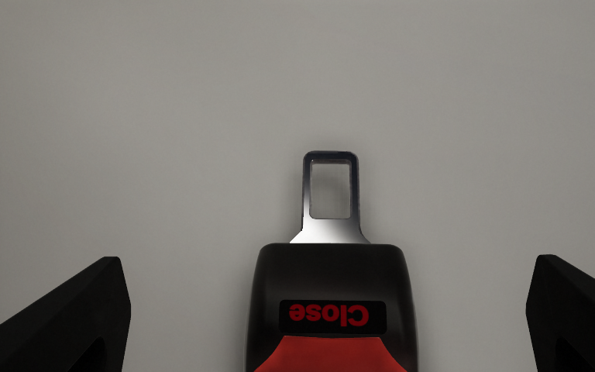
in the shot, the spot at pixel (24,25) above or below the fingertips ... above
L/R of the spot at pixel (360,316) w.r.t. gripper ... right
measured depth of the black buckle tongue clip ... 186 millimetres
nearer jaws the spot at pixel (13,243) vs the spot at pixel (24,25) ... the spot at pixel (13,243)
